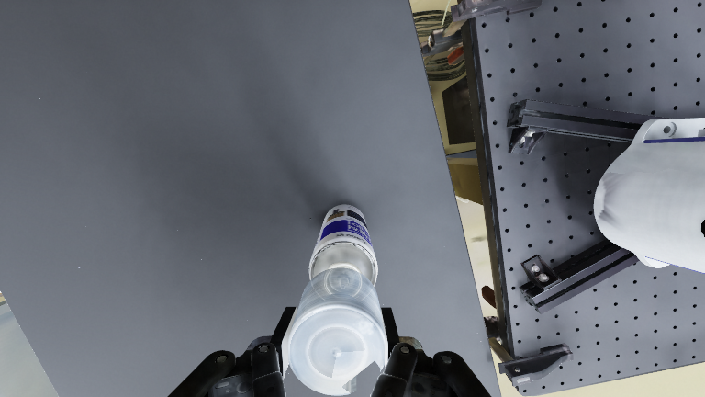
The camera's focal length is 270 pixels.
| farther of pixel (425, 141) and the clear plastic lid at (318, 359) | Pixel (425, 141) |
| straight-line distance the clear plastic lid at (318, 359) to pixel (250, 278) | 11.2 inches |
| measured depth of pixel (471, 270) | 16.0 inches |
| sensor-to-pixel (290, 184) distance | 15.0 inches |
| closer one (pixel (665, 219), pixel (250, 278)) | Pixel (665, 219) |
